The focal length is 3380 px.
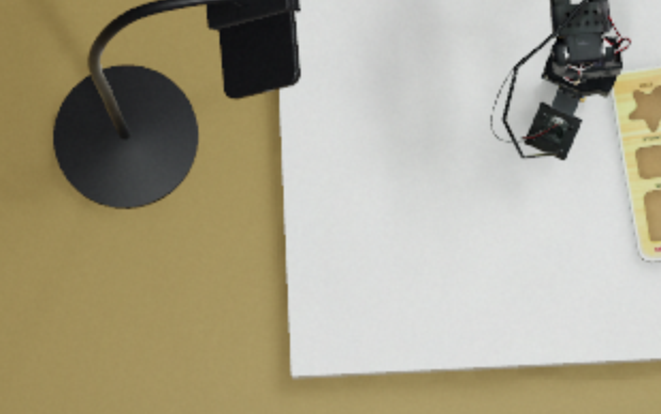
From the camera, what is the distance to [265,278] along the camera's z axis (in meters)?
3.231

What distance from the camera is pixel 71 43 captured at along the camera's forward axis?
10.756 ft

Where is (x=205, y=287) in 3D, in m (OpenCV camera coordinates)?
(-0.119, 0.076, 3.231)

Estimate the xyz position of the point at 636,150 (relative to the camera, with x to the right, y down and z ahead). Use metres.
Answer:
(0.291, -0.054, 3.216)

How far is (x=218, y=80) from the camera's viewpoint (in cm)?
326.7

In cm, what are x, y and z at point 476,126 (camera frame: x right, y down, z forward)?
(13.9, -7.6, 323.0)

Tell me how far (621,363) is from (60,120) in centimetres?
58.5

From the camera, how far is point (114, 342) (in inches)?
126.94

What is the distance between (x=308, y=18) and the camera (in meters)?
3.255

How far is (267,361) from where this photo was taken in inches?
126.62

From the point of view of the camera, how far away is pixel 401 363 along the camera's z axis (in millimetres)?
3190

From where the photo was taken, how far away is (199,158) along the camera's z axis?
325.4 cm

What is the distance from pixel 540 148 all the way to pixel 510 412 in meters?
0.253

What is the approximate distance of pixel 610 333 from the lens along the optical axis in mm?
3189
